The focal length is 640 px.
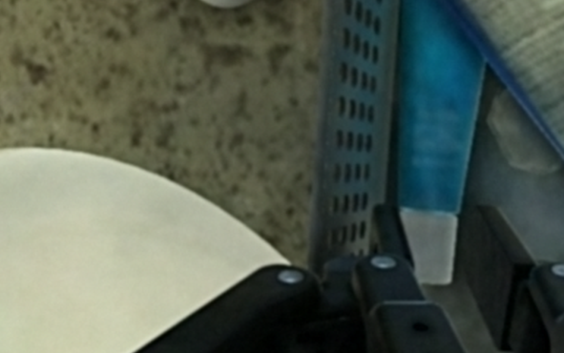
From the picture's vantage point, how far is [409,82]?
18.8 centimetres

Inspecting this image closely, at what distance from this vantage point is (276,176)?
215 millimetres

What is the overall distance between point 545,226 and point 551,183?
1.3cm

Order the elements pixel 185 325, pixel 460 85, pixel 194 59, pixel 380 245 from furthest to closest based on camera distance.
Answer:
pixel 194 59
pixel 460 85
pixel 380 245
pixel 185 325

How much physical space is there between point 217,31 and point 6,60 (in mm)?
85

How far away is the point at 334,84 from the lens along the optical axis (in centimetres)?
15.2

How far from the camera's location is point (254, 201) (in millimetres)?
217

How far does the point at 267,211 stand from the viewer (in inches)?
8.51

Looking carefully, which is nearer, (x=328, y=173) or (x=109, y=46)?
(x=328, y=173)

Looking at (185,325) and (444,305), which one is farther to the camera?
(444,305)

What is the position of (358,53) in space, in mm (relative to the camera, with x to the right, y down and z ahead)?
(20, -32, 167)

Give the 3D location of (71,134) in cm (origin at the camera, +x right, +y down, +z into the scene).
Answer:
(-7.8, -1.6, 23.6)

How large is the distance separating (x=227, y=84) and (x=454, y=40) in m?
0.076

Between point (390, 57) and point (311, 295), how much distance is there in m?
0.101

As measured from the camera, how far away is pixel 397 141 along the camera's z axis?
201 millimetres

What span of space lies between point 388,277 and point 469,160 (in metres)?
0.087

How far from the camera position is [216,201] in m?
0.221

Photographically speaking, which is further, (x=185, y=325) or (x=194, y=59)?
(x=194, y=59)

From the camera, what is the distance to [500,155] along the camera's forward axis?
0.193 meters

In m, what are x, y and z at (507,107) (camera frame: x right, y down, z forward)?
(0.067, -0.020, 0.190)

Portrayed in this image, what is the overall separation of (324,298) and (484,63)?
98 millimetres

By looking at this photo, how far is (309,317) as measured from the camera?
0.119 meters

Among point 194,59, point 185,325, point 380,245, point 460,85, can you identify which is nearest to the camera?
point 185,325
